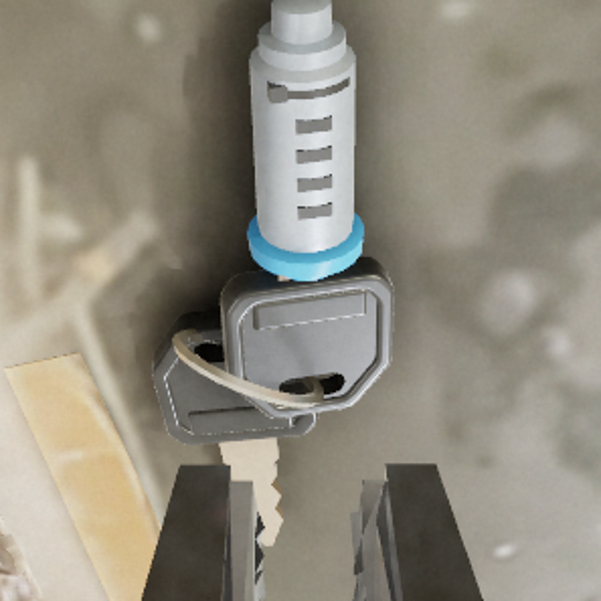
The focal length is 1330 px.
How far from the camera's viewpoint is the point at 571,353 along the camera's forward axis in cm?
20.2

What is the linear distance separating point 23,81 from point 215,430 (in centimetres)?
6.2

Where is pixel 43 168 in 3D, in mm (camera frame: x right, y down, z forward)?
(-34, -17, 180)

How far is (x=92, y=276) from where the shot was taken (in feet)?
0.628

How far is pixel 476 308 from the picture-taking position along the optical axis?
196 mm

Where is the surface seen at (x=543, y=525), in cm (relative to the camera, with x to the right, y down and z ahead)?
(4.2, 3.9, 22.8)

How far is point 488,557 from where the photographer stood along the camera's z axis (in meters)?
0.234

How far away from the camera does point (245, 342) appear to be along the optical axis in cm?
18.3

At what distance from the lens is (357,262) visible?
0.599ft

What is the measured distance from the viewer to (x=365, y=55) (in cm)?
16.9

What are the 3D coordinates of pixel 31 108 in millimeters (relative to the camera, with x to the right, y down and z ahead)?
(-35, -25, 174)

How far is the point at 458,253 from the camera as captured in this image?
0.190 m

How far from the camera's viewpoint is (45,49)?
0.168m
